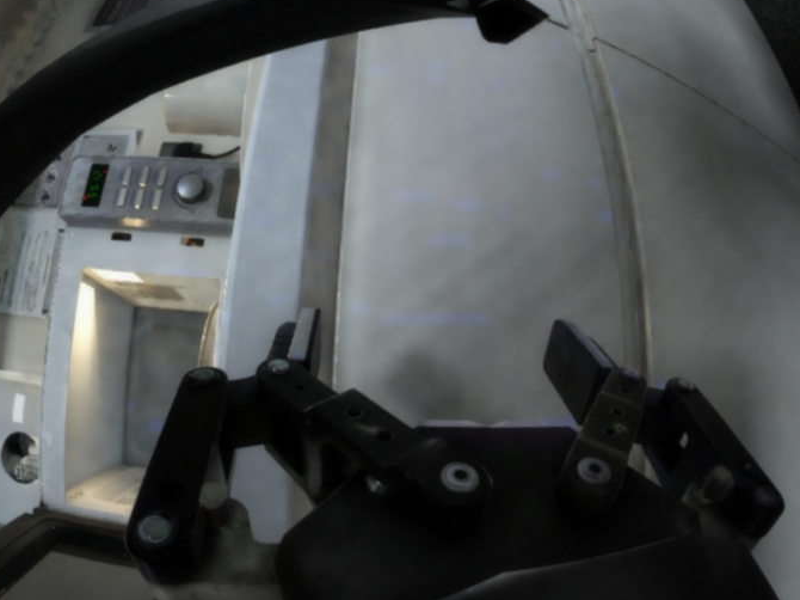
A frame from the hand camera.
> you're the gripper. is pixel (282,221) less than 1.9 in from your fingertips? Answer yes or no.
No
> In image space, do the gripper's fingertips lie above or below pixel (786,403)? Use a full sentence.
In the picture, the gripper's fingertips are above pixel (786,403).
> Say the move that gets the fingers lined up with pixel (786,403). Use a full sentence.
To face pixel (786,403) head-on, the hand should translate 14.1 in to the right and 4.6 in down.
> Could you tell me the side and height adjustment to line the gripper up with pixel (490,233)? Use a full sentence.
Along its own axes, the gripper should go toward pixel (490,233) by 1.6 in to the right and 0.7 in up.
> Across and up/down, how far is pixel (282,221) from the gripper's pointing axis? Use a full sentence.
In the gripper's frame, pointing the fingers straight at pixel (282,221) calls for a shift of 2.6 in to the left and 1.1 in up.
